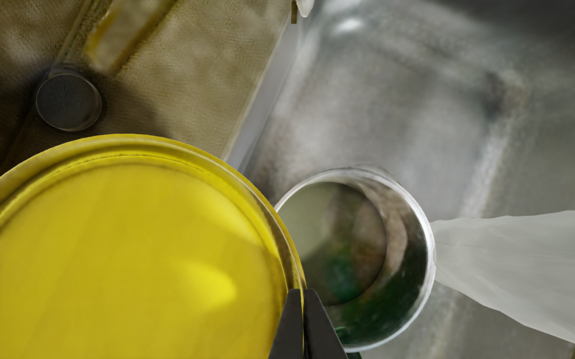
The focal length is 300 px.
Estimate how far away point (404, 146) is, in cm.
33.0
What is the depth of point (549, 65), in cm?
29.2
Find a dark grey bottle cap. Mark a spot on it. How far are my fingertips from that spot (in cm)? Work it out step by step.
Where the fingertips would meet: at (301, 301), depth ≈ 9.5 cm
Dark grey bottle cap: at (58, 107), depth ≈ 16.3 cm
Ahead = object depth - fingertip depth = 16.3 - 9.5 = 6.8 cm
Right of the fingertips ≈ -12.8 cm
Down from the fingertips ≈ -7.7 cm
Straight-line distance = √(ahead² + right² + down²) = √(6.8² + (-12.8)² + (-7.7)²) = 16.4 cm
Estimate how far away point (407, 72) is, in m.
0.334
